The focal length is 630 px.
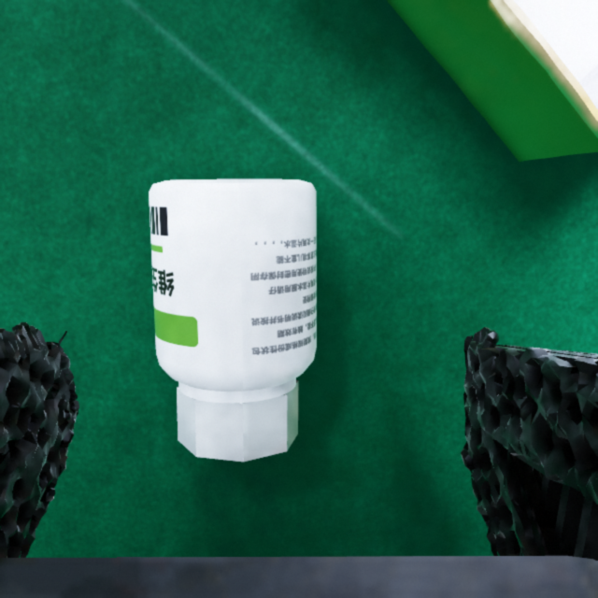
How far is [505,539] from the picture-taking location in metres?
0.083

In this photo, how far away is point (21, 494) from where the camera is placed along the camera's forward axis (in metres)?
0.084

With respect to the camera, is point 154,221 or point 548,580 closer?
point 548,580

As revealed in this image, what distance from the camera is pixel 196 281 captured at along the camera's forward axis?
114 mm

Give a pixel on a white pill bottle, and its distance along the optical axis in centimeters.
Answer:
(219,266), 11.3 centimeters

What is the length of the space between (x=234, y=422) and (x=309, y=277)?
3.2 cm

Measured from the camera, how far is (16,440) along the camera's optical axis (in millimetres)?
85

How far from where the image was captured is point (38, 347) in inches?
3.47

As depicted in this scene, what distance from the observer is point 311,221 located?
0.122 meters

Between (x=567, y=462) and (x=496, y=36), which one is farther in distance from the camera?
(x=496, y=36)

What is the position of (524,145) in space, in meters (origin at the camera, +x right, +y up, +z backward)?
(0.048, 0.032, -0.133)

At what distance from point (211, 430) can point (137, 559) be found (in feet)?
0.354

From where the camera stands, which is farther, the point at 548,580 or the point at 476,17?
the point at 476,17

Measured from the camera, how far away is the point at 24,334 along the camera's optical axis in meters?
0.086

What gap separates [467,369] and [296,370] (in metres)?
0.037

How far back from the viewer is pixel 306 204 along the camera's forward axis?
0.120m

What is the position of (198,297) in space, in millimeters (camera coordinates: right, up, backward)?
(-18, 0, -115)
